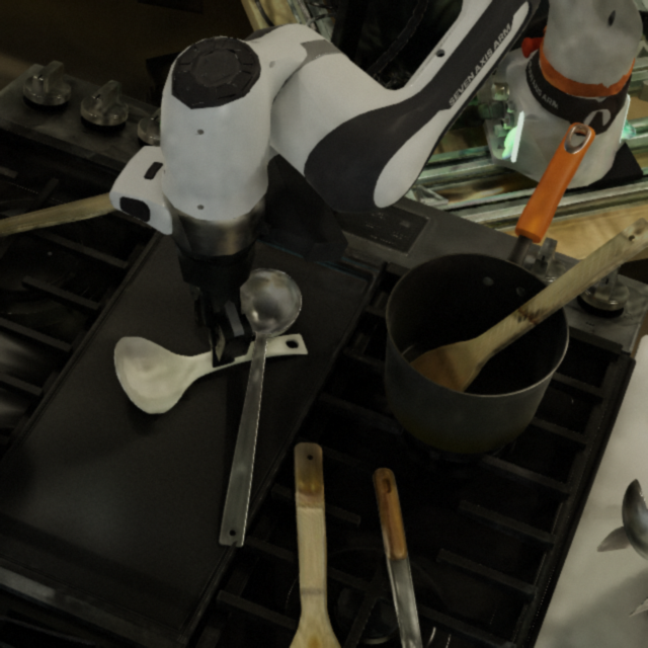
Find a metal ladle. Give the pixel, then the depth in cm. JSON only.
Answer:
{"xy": [267, 305], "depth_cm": 156.8}

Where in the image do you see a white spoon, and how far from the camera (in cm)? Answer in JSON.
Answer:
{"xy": [151, 393], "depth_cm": 149.4}

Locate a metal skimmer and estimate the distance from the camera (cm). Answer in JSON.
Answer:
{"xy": [408, 633], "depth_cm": 135.1}

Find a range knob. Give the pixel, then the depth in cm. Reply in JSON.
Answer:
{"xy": [37, 90], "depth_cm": 174.1}

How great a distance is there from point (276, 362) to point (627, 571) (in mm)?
388

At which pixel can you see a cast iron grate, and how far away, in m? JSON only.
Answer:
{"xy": [538, 586], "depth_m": 1.407}

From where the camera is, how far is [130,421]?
1.476m

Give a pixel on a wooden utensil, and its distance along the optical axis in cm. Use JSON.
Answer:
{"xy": [617, 250], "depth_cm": 143.0}

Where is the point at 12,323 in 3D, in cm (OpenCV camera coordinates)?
(-30.4, 0.0, 153.1)

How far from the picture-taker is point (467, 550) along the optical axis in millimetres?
1473

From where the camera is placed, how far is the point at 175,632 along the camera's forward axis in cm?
134.3

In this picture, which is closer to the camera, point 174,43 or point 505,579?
point 505,579

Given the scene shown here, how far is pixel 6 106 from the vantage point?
1.749 meters

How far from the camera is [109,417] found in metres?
1.477

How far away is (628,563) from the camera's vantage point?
1454 mm

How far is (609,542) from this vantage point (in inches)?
50.62

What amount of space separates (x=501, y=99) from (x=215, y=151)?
836mm

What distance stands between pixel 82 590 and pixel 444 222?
1.985 ft

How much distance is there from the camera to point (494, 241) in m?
1.710

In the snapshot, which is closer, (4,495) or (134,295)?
(4,495)

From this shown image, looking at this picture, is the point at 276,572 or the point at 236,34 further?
the point at 236,34

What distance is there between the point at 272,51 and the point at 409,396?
1.195 ft

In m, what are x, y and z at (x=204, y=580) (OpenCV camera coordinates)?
(-0.106, 0.226, 1.378)
